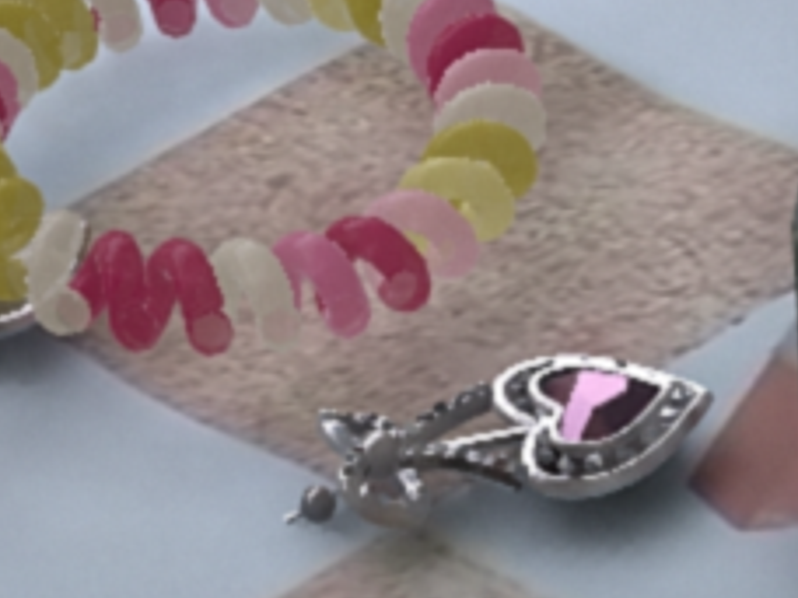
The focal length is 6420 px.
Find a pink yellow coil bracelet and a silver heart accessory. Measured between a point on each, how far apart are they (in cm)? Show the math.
Pink yellow coil bracelet: pixel (446, 54), depth ~ 62.7 cm
Silver heart accessory: pixel (575, 456), depth ~ 57.5 cm
Difference in the image plane ~ 4.1 cm
Depth difference = 62.7 - 57.5 = 5.2 cm
Distance = sqrt(difference in the image plane**2 + depth difference**2) = sqrt(4.1**2 + 5.2**2) = 6.6 cm
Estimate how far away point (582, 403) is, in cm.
57.8
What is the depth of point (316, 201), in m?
0.625
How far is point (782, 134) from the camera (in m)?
0.630
